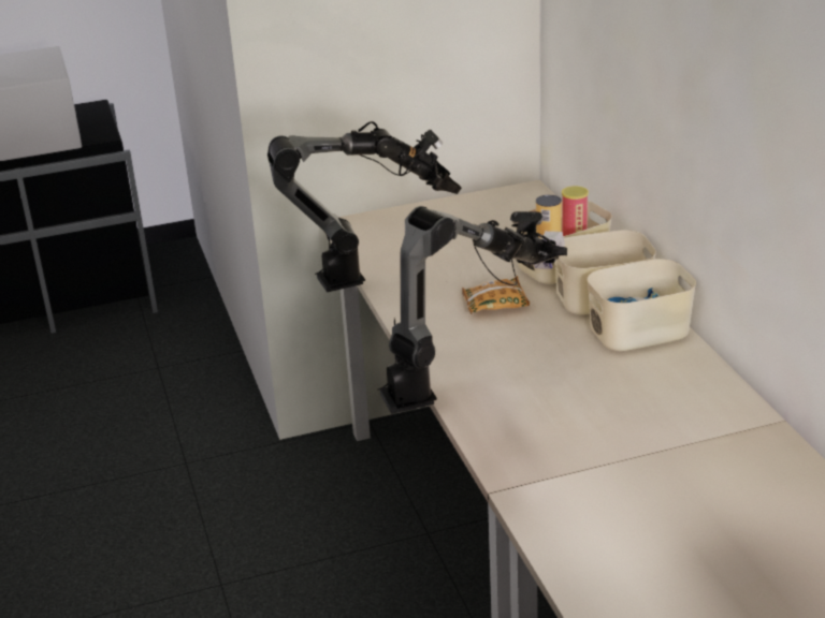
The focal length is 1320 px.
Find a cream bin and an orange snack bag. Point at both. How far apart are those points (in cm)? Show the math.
Cream bin: at (640, 327), depth ≈ 312.5 cm
Orange snack bag: at (508, 298), depth ≈ 334.1 cm
Gap in the image plane ≈ 30.6 cm
Depth gap = 334.1 − 312.5 = 21.6 cm
Straight-line distance = √(gap in the image plane² + depth gap²) = √(30.6² + 21.6²) = 37.5 cm
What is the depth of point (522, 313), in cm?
334.1
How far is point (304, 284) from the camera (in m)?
3.965
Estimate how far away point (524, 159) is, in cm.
399.0
